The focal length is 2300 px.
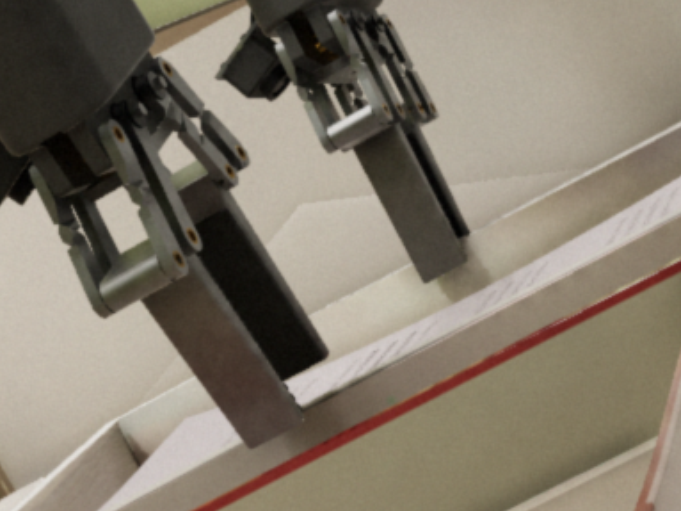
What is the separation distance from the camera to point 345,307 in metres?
1.030

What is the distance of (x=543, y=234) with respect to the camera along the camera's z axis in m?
0.997

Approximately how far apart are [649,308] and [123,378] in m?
0.859

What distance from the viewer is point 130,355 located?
1478 mm

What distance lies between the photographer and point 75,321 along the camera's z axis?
4.861 feet

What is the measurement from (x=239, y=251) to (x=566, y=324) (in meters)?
0.152

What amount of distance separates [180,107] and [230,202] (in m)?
0.036

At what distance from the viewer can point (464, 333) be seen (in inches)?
29.35

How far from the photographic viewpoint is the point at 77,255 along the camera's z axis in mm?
712

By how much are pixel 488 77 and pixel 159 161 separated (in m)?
0.676

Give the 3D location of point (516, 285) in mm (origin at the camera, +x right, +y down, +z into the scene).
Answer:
(71, 12, 938)

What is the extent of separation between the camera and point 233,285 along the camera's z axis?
2.567 ft

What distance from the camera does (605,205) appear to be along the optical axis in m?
0.987

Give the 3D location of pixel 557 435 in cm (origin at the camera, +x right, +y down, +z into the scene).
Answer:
(6.3, 5.2, 66.8)

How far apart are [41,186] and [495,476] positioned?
0.168 meters

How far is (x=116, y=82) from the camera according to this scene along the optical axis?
0.715 meters

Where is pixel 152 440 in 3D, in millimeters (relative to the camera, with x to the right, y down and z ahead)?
(-88, 86, 1064)
